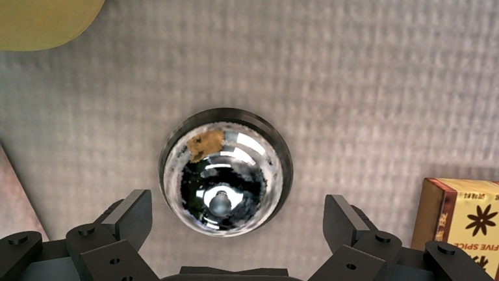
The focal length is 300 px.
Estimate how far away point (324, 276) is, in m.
0.073
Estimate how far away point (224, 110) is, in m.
0.172
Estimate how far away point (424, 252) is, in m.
0.098
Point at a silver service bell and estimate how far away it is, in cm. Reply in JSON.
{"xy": [238, 155], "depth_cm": 14.9}
